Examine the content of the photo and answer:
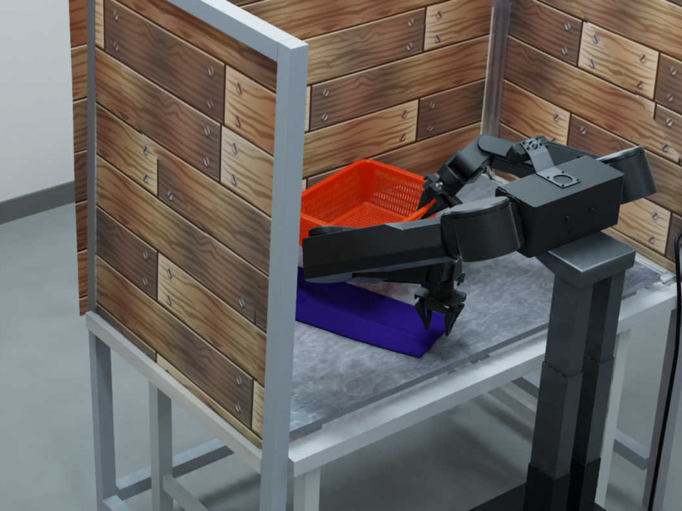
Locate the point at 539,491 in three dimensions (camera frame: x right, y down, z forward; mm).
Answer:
(433, 516, 3515)

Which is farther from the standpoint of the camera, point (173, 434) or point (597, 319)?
point (173, 434)

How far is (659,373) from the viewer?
493.0 cm

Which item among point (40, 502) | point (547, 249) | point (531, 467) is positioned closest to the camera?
point (547, 249)

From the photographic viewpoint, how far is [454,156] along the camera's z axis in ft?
12.369

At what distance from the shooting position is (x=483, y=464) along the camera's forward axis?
14.767 ft

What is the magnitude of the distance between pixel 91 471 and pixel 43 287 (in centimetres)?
100.7

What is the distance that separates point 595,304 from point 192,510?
123.0 cm

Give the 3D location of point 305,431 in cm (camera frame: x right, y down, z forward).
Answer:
(-7.3, 36.8, 334.9)

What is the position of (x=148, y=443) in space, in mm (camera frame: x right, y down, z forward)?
(-543, 531, 4523)

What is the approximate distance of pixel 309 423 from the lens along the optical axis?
334.6 cm

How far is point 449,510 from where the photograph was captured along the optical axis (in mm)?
4316

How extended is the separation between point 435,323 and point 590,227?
0.528 metres

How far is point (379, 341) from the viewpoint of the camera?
3.618 meters

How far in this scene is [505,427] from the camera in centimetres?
465.9

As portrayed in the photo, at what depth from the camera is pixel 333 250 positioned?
10.880 ft

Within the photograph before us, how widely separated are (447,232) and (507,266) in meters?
0.781

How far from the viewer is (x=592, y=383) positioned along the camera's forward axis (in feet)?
11.222

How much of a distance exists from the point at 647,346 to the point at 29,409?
1.921 m

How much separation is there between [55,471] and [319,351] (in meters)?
1.161

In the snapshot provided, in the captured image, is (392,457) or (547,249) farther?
(392,457)

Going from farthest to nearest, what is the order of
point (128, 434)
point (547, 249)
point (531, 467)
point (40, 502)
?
1. point (128, 434)
2. point (40, 502)
3. point (531, 467)
4. point (547, 249)

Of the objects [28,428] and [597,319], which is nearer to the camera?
[597,319]
